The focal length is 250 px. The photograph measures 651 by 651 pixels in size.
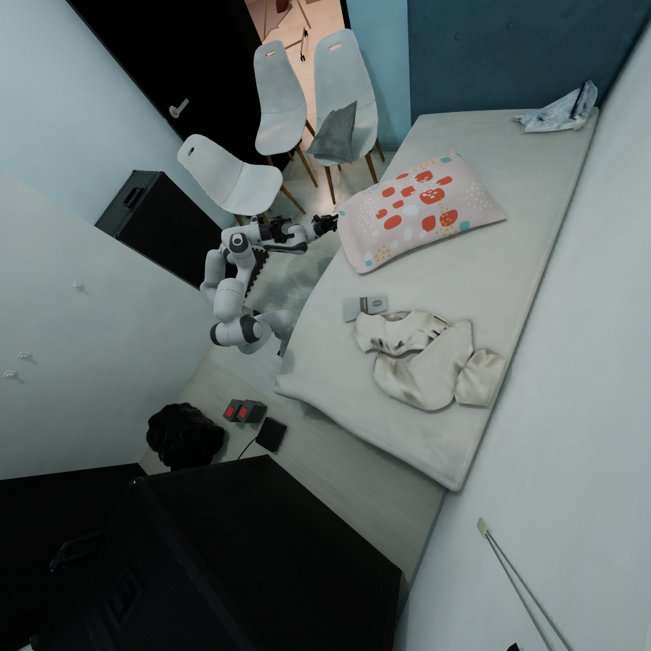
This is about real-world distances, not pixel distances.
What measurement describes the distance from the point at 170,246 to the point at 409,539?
2.13 m

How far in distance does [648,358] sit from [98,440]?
7.498ft

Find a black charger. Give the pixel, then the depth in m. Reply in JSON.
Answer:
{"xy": [272, 433], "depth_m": 1.514}

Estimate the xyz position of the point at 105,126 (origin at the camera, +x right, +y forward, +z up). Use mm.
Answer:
(-1317, 1500, 1192)

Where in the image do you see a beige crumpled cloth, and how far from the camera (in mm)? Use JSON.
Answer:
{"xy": [479, 385], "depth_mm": 883}

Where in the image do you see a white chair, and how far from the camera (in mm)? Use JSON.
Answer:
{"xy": [261, 185], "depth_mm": 1834}

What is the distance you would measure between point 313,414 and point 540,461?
1204mm

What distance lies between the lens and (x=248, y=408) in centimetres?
151.5

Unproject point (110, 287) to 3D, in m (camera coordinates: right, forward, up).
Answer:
(-1.140, 1.332, 0.204)

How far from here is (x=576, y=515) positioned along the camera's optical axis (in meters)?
0.32

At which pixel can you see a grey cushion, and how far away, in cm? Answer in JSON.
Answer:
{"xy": [337, 127], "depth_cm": 155.4}

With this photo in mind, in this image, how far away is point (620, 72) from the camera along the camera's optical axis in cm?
118.8

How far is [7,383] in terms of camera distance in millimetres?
1136

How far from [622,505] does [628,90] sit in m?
1.47

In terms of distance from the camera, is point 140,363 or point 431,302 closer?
point 431,302

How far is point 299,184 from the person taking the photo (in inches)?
92.70

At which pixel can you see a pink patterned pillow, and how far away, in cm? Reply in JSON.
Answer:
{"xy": [408, 201], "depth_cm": 113.9}

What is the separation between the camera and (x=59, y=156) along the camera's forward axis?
54.88 inches

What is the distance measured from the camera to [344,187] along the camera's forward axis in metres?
2.14

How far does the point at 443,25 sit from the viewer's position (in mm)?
1231

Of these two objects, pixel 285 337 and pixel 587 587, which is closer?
pixel 587 587

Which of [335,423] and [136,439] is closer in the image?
[335,423]
